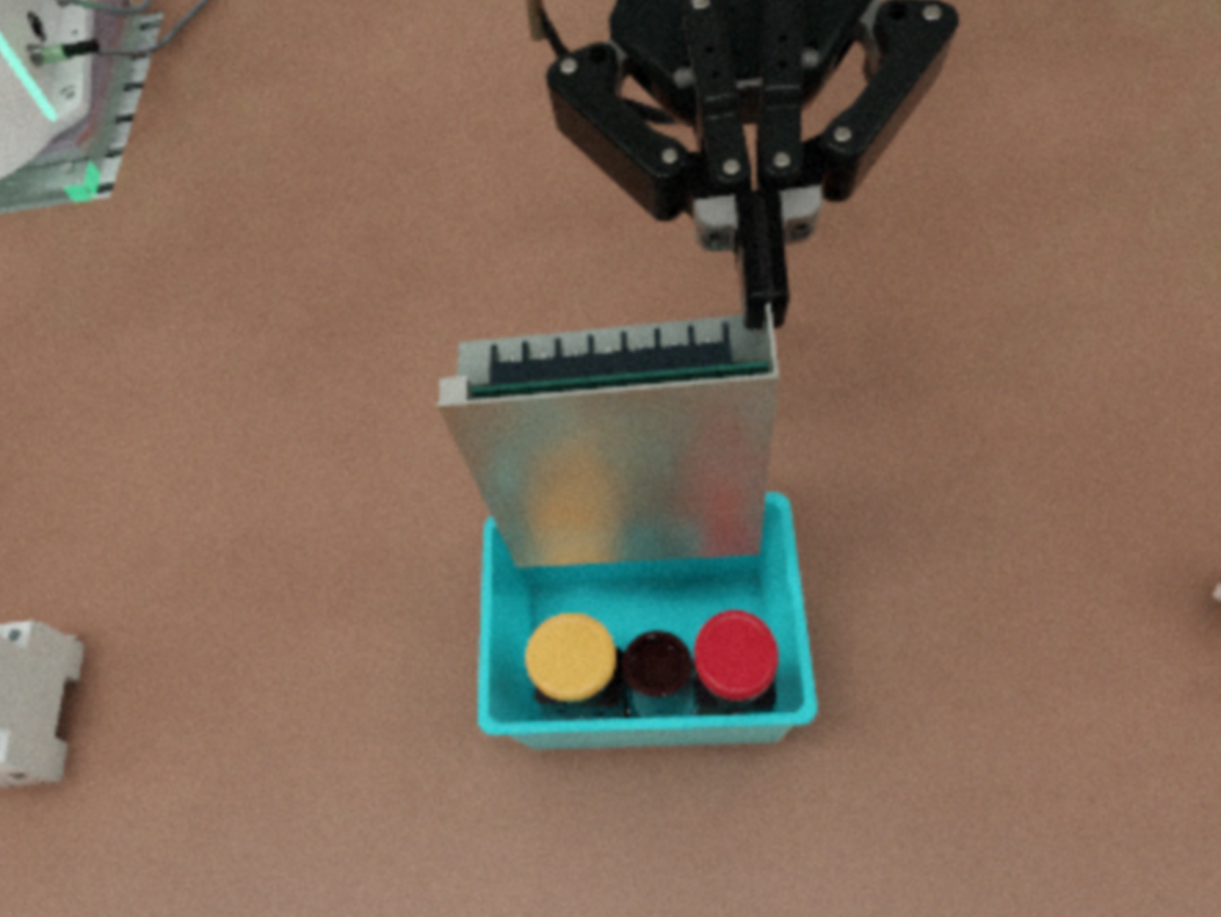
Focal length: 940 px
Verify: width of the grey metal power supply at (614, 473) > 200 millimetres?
No.
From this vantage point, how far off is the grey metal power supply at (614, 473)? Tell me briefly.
That's 321 millimetres.
